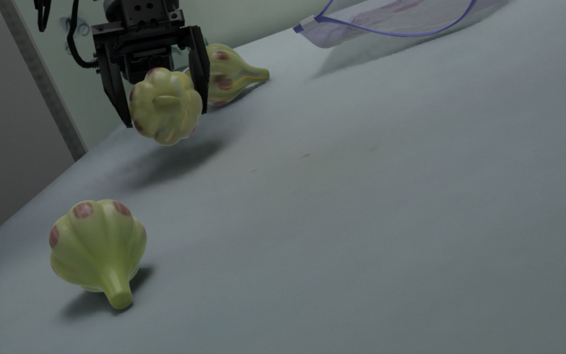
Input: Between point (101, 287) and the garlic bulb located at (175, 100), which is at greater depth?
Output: garlic bulb located at (175, 100)
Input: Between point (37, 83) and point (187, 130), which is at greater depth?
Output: point (37, 83)
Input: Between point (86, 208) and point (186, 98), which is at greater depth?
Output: point (186, 98)
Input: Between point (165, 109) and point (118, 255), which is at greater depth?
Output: point (165, 109)
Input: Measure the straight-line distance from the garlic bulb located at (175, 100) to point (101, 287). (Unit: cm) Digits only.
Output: 25.5
